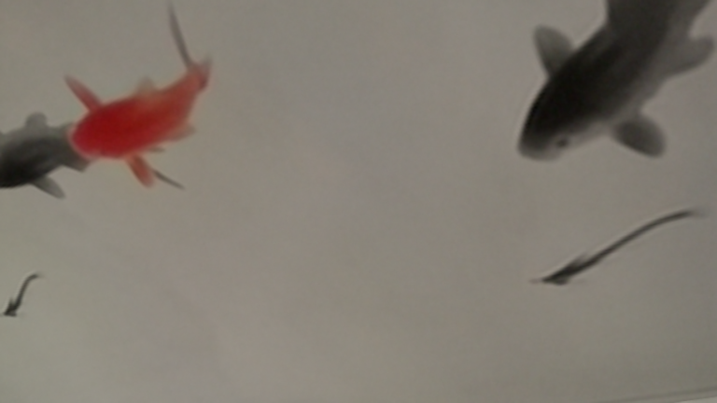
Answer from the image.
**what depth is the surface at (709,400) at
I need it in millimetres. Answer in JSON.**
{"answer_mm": 336}

